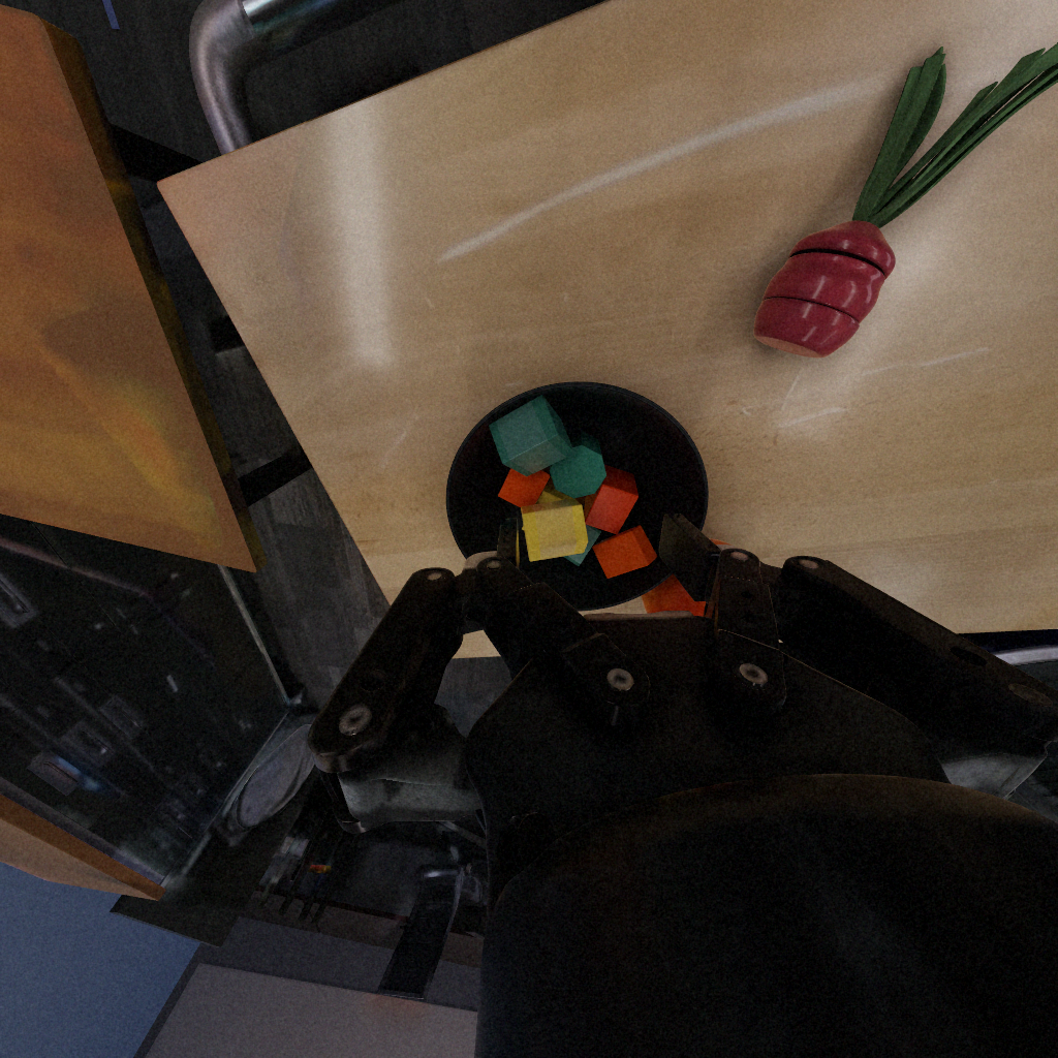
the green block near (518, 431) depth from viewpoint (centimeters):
19.6
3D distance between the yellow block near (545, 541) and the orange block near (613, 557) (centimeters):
6.6
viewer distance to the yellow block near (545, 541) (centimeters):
22.3
